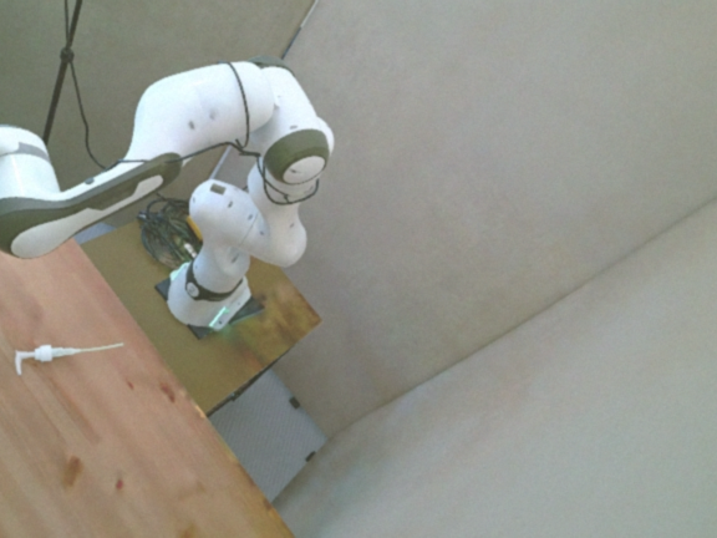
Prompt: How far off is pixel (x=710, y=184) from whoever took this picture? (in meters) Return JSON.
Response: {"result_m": 1.17}

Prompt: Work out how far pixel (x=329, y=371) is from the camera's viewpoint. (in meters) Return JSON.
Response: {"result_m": 1.97}

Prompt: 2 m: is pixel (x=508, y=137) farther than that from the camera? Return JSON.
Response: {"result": false}

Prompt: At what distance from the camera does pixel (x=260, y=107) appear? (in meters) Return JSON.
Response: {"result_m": 0.83}

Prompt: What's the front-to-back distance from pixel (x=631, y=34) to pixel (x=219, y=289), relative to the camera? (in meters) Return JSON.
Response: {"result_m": 0.17}

